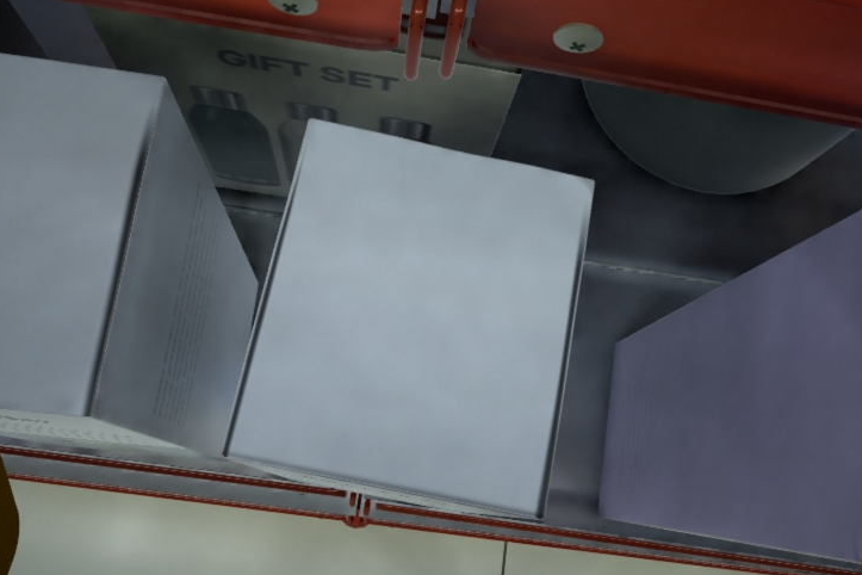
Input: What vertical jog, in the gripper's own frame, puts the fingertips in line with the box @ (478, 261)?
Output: down by 56 millimetres
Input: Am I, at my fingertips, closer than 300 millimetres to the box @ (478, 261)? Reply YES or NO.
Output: YES
